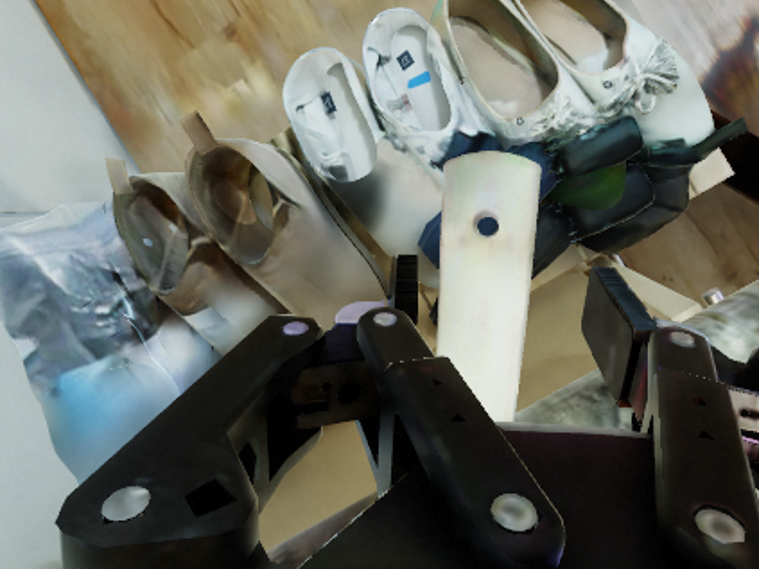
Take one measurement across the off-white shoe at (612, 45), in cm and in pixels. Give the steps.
Actual span ≈ 7.0 cm
Edges: (572, 78), (638, 25)
Apparent span = √((638 − 572)² + (78 − 25)²) = 85 px
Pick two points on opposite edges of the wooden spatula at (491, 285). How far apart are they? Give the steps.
Actual span ≈ 2.5 cm
Edges: (439, 281), (529, 289)
Apparent span = √((529 − 439)² + (289 − 281)²) = 90 px
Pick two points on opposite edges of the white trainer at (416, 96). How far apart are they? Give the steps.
Actual span ≈ 7.3 cm
Edges: (384, 117), (451, 76)
Apparent span = √((451 − 384)² + (117 − 76)²) = 79 px
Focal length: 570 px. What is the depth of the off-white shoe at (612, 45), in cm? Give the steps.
Depth = focal length × actual span ÷ apparent span = 570 × 7.0 ÷ 85 = 46.9 cm
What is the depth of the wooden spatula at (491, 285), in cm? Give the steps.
Depth = focal length × actual span ÷ apparent span = 570 × 2.5 ÷ 90 = 15.8 cm
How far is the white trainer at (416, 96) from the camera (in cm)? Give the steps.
Depth = focal length × actual span ÷ apparent span = 570 × 7.3 ÷ 79 = 52.7 cm
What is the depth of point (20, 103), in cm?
88.1
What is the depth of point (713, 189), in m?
0.961
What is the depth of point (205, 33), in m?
1.061
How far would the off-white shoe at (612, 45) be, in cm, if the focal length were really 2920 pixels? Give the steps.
Depth = focal length × actual span ÷ apparent span = 2920 × 7.0 ÷ 85 = 240.5 cm
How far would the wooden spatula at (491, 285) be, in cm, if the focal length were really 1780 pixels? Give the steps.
Depth = focal length × actual span ÷ apparent span = 1780 × 2.5 ÷ 90 = 49.4 cm
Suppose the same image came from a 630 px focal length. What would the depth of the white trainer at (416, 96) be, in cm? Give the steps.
Depth = focal length × actual span ÷ apparent span = 630 × 7.3 ÷ 79 = 58.2 cm
